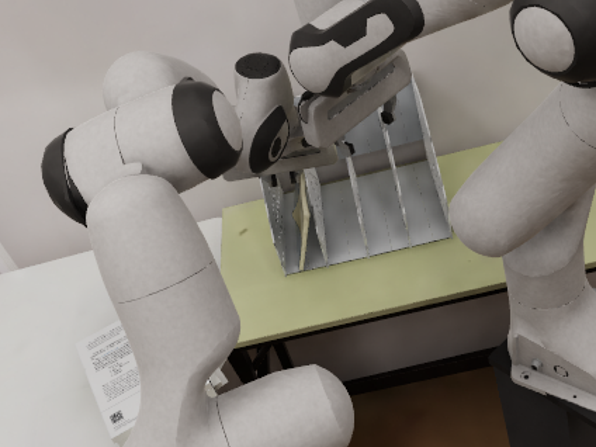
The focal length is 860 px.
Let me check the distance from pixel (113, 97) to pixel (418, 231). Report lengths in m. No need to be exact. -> about 0.8 m
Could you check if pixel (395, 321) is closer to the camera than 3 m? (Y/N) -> Y
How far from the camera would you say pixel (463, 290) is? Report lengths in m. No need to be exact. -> about 1.5 m
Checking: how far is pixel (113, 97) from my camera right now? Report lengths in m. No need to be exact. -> about 1.0 m
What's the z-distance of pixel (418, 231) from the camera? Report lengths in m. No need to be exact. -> about 1.7 m
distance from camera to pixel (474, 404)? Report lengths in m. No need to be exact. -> about 2.2 m
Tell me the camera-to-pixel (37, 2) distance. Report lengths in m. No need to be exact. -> about 1.6 m
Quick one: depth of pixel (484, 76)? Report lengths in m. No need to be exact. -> about 1.7 m
